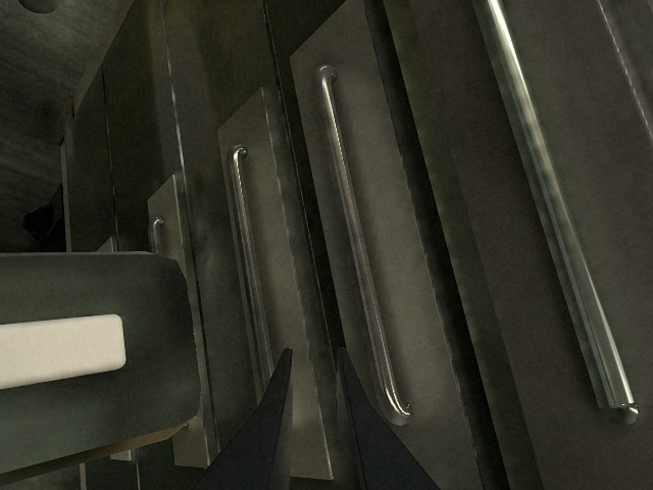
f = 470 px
For alignment with the surface at (x=228, y=164), how should the TCP move sideways and vertically in the tool frame, in centimetres?
left 5.3, then up 3.8
For alignment with the surface at (x=221, y=26), how should the TCP move sideways and vertically in the tool frame, in centimetres?
left 6.4, then up 12.1
For alignment with the surface at (x=228, y=47), how should the TCP move sideways and vertically in the tool frame, in centimetres?
left 5.9, then up 10.7
